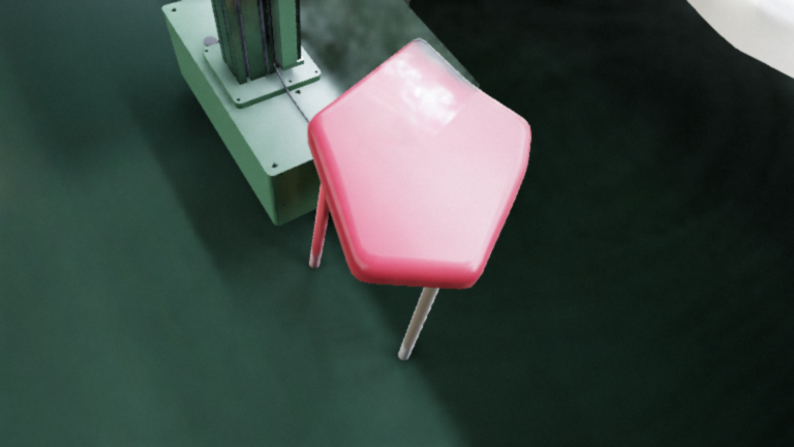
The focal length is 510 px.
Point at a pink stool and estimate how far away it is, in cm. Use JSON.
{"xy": [438, 150], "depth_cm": 71.2}
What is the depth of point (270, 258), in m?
1.116
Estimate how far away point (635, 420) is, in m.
1.053
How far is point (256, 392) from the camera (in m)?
0.977
